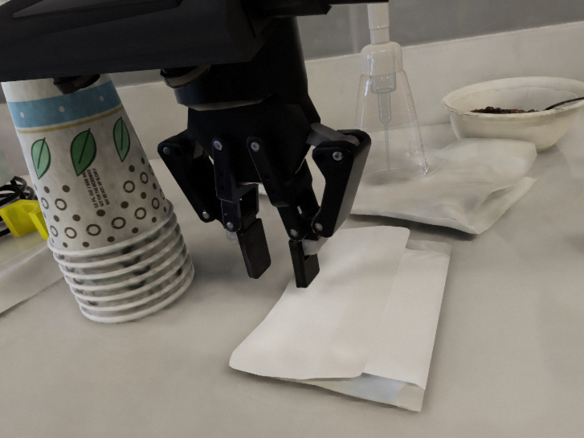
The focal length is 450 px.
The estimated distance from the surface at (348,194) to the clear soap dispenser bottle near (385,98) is twenty centimetres.
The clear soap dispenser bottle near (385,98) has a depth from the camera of forty-two centimetres.
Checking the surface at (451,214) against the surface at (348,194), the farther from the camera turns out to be the surface at (451,214).
